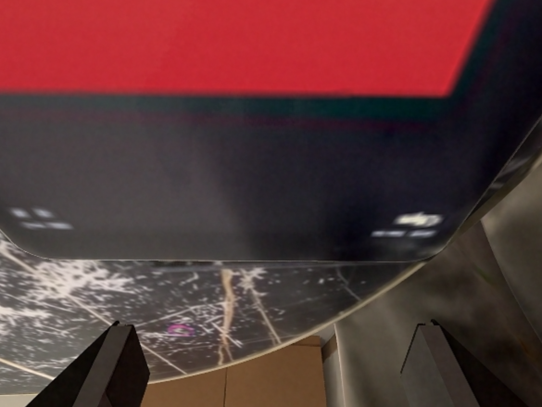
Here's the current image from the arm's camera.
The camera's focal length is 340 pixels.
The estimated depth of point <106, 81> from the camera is 8.0cm.
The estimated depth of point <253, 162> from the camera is 10.0cm.
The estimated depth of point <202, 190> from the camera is 10.9cm.
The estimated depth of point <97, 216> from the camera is 11.8cm.
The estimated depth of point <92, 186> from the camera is 10.7cm.
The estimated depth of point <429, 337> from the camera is 9.6cm.
